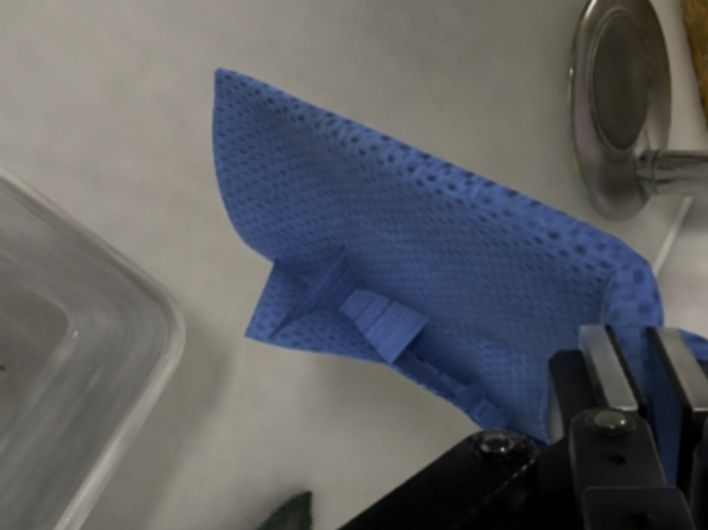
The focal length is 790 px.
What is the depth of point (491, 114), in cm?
56.7
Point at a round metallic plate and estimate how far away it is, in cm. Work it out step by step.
Position in the image: (611, 59)
Edge pixels: (620, 17), (620, 149)
Apparent span = 149 - 17 = 132 px
True span ≈ 11.6 cm
Depth = focal length × true span / apparent span = 790 × 11.6 / 132 = 69.4 cm
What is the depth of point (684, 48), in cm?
85.4
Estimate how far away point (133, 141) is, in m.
0.346
